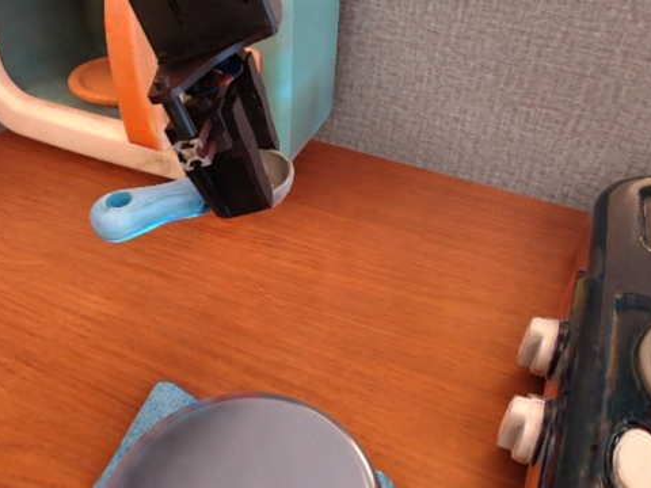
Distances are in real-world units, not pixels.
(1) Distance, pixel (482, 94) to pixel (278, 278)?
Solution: around 18.5 centimeters
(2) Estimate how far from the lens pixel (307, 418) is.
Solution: around 21.5 centimeters
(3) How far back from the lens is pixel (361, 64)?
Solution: around 41.7 centimeters
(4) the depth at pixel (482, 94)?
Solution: around 39.4 centimeters
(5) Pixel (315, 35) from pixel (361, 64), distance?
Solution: around 6.4 centimeters
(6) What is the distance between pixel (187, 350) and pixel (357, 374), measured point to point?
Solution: around 8.0 centimeters
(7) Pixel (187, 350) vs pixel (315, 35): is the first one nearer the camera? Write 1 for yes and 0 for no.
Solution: 1
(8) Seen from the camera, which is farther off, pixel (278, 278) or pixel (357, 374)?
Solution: pixel (278, 278)
